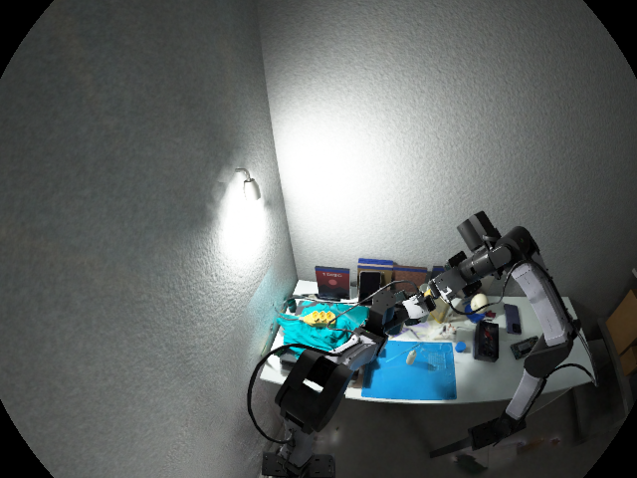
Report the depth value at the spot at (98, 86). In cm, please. 19.5 centimeters
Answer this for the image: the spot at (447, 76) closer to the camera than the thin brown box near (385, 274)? Yes
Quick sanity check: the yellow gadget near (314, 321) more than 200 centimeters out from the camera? No
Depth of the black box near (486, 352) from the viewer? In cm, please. 68.1 centimeters
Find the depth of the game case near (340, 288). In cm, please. 97.1 centimeters
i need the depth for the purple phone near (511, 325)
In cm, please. 74.1 centimeters
